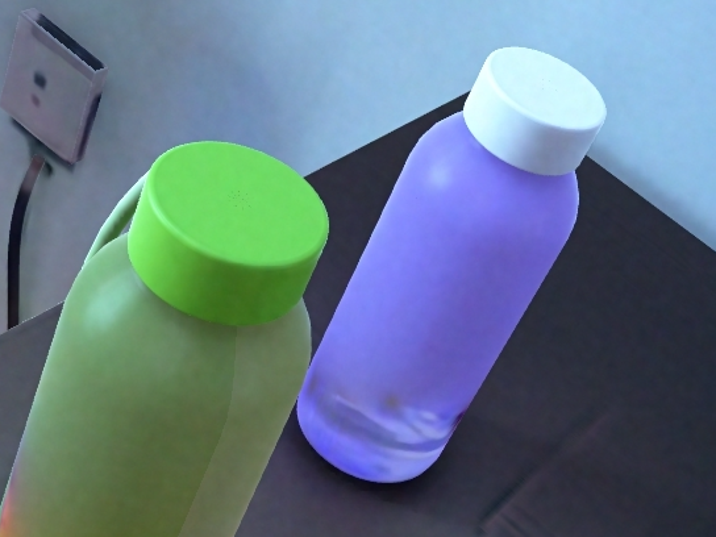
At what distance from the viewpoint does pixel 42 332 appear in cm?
58.2

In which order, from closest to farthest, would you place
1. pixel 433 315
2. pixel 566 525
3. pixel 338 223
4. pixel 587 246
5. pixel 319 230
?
pixel 319 230 → pixel 433 315 → pixel 566 525 → pixel 338 223 → pixel 587 246

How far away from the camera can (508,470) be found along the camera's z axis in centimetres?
61.5

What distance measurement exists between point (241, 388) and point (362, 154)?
409 mm

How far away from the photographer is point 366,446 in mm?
561

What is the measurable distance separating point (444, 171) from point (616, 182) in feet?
1.187

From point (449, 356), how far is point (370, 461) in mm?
68

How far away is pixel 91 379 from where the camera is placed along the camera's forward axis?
361 millimetres

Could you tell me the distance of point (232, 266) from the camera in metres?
0.336

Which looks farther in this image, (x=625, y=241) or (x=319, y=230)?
(x=625, y=241)

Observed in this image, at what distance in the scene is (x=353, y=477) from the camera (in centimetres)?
58.1

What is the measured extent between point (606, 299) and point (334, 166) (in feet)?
0.536

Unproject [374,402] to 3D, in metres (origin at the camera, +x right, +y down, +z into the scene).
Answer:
(0.007, 0.053, 0.546)

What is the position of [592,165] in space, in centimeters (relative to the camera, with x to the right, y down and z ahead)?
(14.4, -6.3, 83.3)

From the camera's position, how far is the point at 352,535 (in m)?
0.558

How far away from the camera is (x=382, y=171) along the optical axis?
2.462ft

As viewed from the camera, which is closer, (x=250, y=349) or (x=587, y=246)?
(x=250, y=349)

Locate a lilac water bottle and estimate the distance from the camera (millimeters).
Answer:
(488, 221), 485 millimeters
